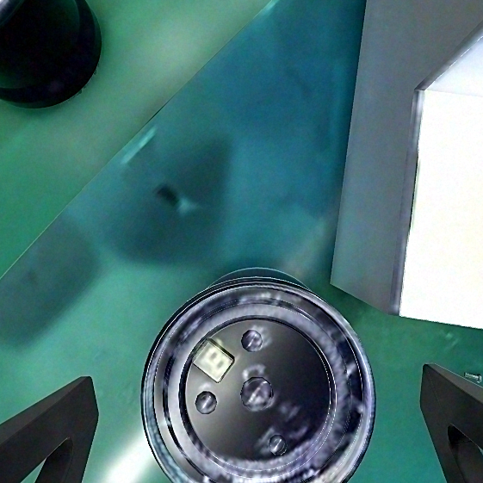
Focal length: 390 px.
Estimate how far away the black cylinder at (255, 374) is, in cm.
11.9
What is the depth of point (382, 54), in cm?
15.4
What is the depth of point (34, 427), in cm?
7.8
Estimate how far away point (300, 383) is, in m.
0.12
